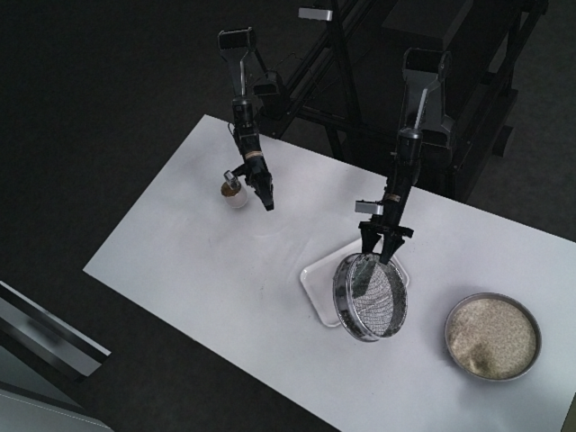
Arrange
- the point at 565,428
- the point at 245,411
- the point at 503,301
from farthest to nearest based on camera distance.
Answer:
the point at 245,411 > the point at 503,301 > the point at 565,428

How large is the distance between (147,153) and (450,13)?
71.89 inches

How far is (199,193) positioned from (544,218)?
1.433 metres

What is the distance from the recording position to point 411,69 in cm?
119.4

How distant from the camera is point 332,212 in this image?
1.565 m

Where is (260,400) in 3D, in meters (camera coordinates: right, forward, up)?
(-0.110, 2.095, -0.737)

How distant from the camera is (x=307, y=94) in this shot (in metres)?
1.848

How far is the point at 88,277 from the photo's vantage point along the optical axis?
2627mm

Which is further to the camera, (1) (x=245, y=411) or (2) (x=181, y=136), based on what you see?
(2) (x=181, y=136)

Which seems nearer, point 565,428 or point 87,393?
point 565,428

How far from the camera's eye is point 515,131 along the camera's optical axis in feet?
7.941

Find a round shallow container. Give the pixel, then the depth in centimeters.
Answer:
(500,327), 125.1 centimeters

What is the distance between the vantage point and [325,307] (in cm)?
141.6

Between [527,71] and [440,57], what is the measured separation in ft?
5.544

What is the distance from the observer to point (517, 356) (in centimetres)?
121.0

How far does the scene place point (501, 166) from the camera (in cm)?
234.8

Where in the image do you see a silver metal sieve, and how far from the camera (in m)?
[349, 312], 1.131 m

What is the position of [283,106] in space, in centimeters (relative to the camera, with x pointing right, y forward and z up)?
(-1.4, 178.3, 37.3)

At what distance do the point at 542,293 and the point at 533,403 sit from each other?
0.268m

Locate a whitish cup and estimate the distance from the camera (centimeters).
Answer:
[243, 193], 161.7 centimeters
